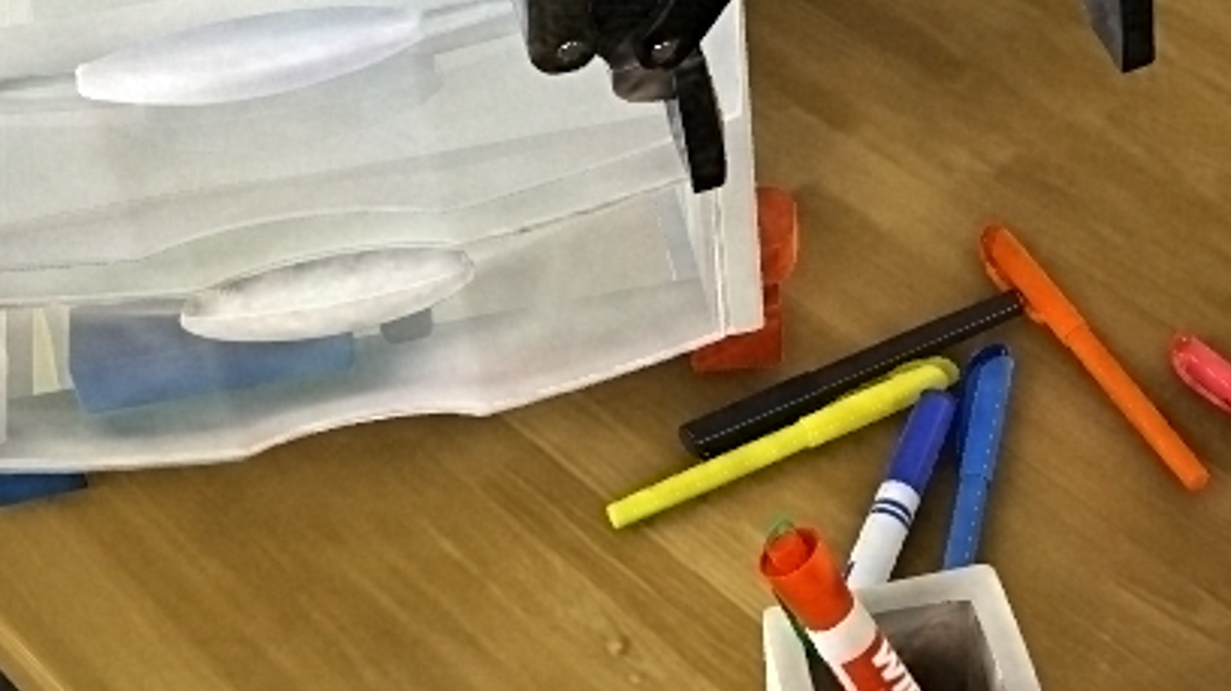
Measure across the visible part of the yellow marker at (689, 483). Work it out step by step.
Real size ≈ 7.5 cm
Opposite edges: (609, 518), (808, 433)
Apparent size = √((808 - 609)² + (518 - 433)²) = 216 px
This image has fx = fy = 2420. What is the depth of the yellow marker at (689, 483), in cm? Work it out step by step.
Distance from the camera = focal length · real size / apparent size = 2420 · 7.5 / 216 = 84.0 cm
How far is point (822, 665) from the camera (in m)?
0.68
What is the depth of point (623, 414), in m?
0.86
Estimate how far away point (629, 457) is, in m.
0.85
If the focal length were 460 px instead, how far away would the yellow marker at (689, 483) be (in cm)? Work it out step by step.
Distance from the camera = focal length · real size / apparent size = 460 · 7.5 / 216 = 16.0 cm
